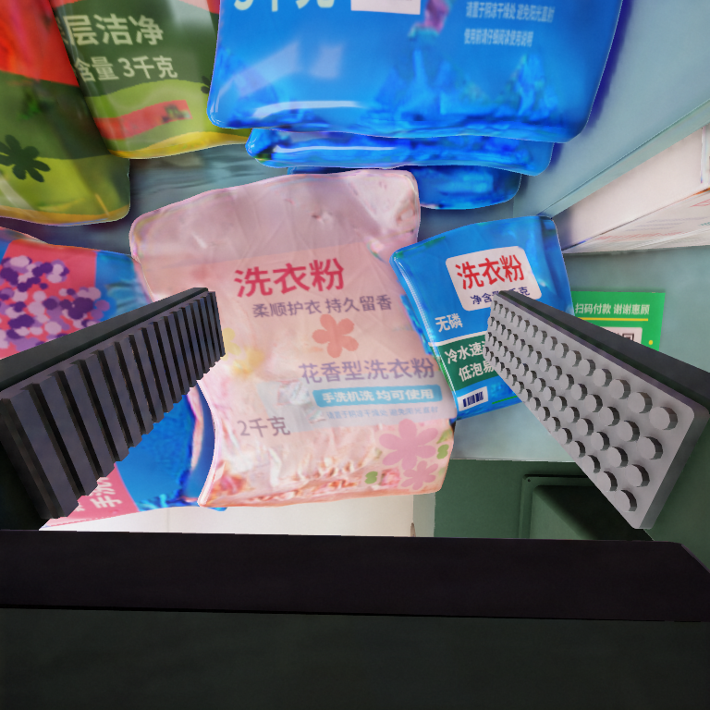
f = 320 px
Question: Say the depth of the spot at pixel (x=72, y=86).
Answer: 0.29 m

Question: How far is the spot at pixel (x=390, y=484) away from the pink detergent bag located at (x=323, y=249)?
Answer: 0.26 m

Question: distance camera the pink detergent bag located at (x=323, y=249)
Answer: 0.30 m

